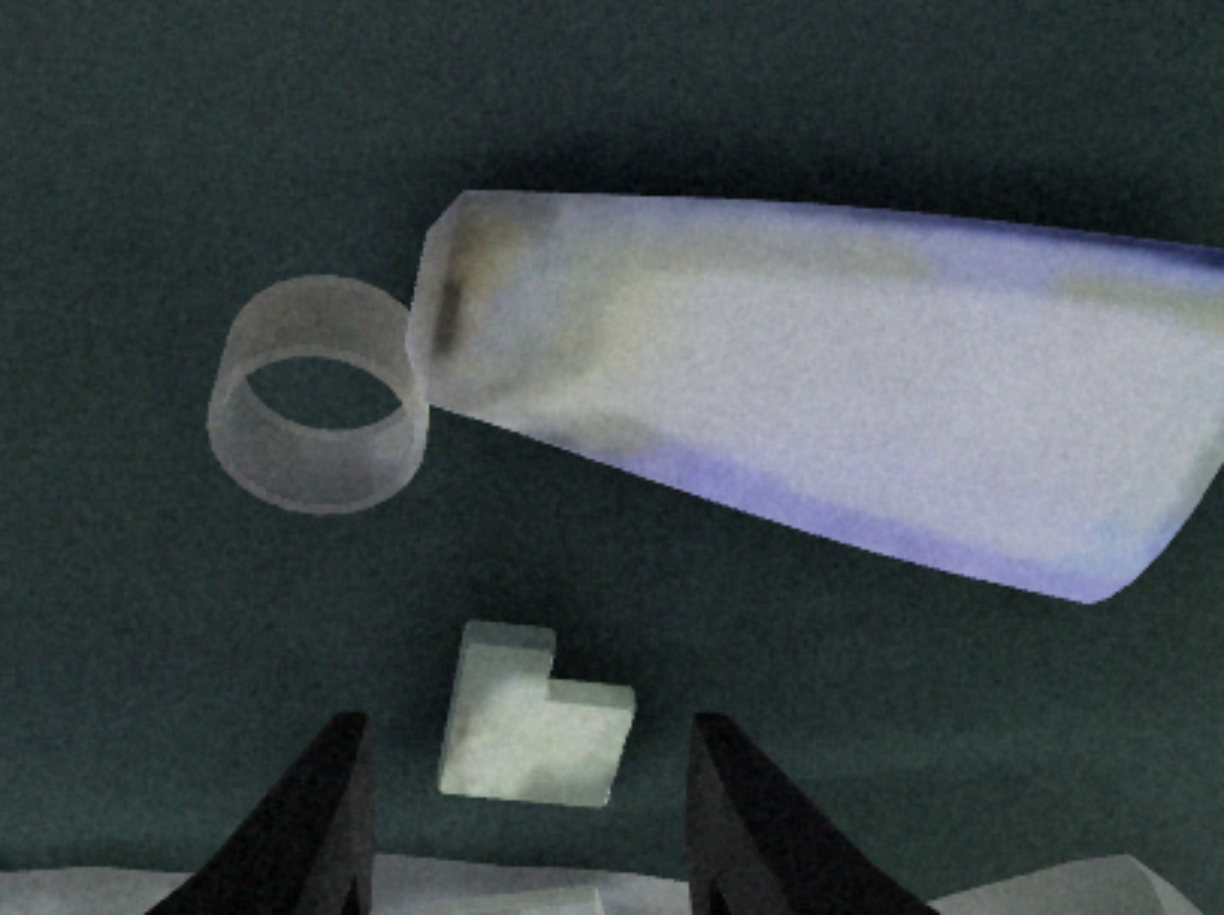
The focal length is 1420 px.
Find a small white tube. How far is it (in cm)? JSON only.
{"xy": [950, 363], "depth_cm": 9.1}
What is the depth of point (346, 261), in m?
0.105
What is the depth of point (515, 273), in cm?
9.1
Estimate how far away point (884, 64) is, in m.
0.096
